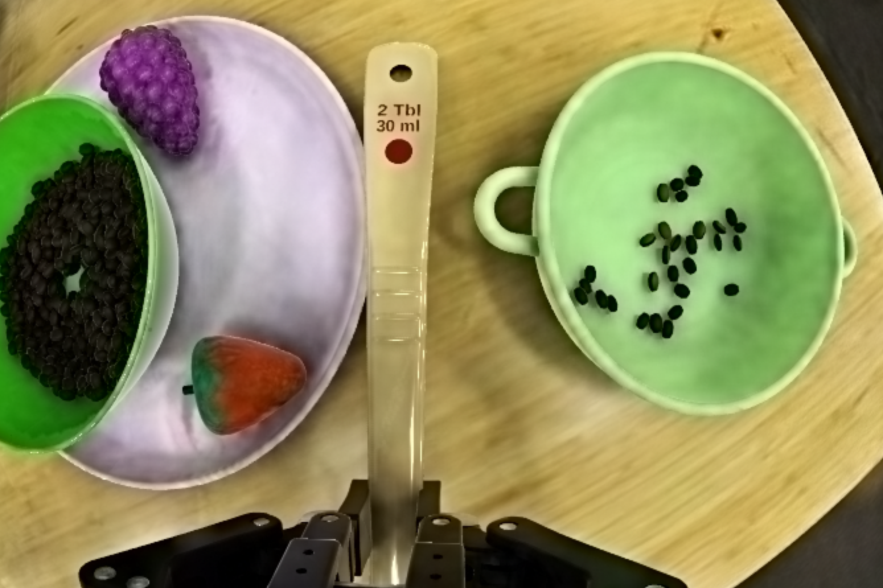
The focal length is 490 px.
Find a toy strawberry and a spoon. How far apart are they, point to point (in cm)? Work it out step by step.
Toy strawberry: at (231, 365), depth ≈ 18.6 cm
Spoon: at (403, 349), depth ≈ 16.4 cm
Difference across the image ≈ 7.1 cm
Depth difference = 18.6 - 16.4 = 2.2 cm
Straight-line distance = √(difference across the image² + depth difference²) = √(7.1² + 2.2²) = 7.4 cm
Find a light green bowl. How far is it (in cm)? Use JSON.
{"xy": [717, 131], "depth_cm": 21.2}
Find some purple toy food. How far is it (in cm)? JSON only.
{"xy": [159, 102], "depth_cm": 19.5}
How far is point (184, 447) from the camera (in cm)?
22.1
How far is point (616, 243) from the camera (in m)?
0.224
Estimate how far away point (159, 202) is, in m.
0.170
